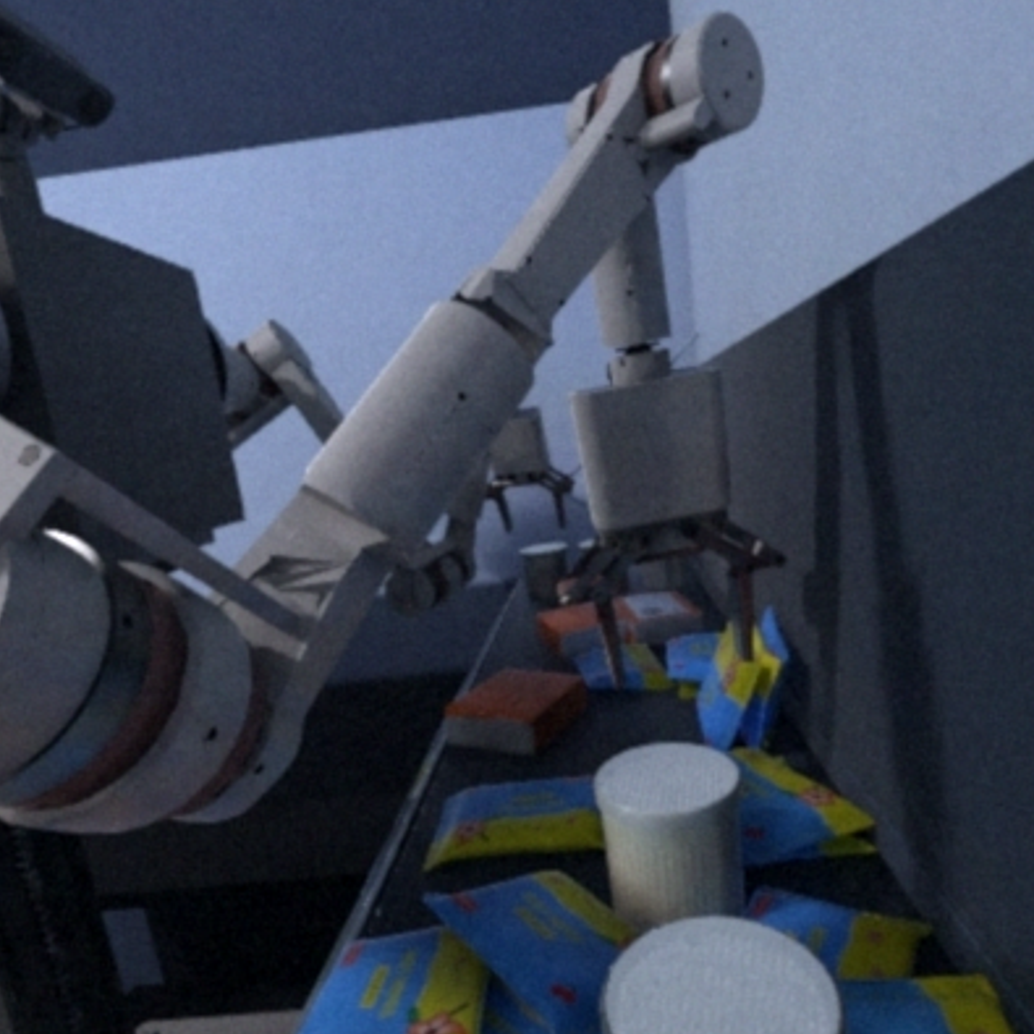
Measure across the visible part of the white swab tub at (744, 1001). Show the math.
Actual size ≈ 7.5 cm
Edge pixels: (602, 1023), (844, 1023)
Apparent size = 844 - 602 = 242 px
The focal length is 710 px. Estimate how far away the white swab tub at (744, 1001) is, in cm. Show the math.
Distance = focal length · actual size / apparent size = 710 · 7.5 / 242 = 22.0 cm
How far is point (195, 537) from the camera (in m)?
0.73
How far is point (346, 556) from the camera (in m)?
0.27
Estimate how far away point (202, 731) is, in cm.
20.2
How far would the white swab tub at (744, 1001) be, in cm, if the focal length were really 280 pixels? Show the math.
Distance = focal length · actual size / apparent size = 280 · 7.5 / 242 = 8.7 cm
